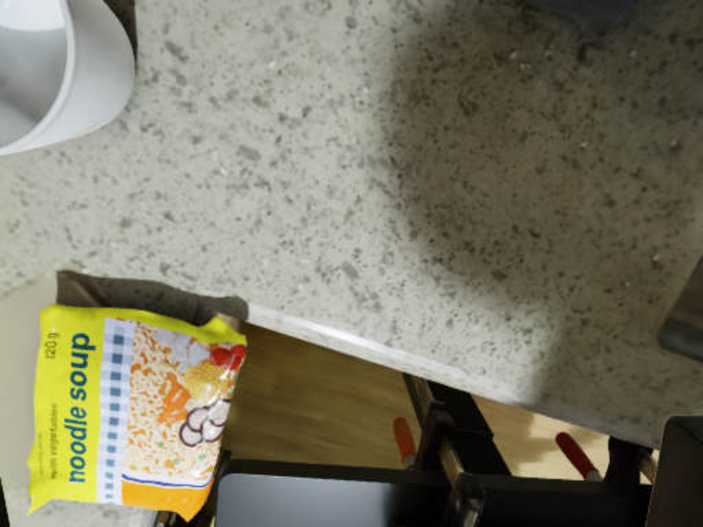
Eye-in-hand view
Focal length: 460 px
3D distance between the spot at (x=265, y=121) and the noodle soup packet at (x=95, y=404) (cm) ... 22
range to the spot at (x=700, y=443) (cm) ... 5
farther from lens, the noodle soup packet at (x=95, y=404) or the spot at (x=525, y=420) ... spot at (x=525, y=420)
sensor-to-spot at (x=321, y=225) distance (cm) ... 33
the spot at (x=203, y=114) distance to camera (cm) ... 30
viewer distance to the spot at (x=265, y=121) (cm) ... 30
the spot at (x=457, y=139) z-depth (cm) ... 31
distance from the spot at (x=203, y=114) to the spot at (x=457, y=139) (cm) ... 17
